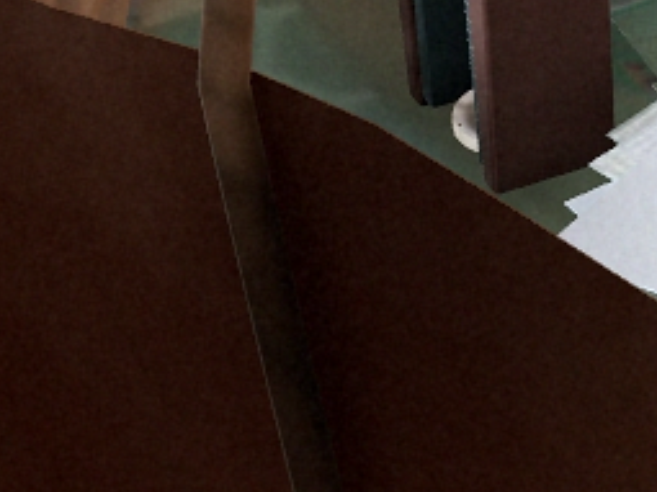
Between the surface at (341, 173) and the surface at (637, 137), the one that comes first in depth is the surface at (341, 173).
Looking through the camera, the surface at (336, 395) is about 47.9 cm away.
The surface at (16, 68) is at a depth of 48.3 cm.
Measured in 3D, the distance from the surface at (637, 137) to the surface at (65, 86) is 51.9 cm.
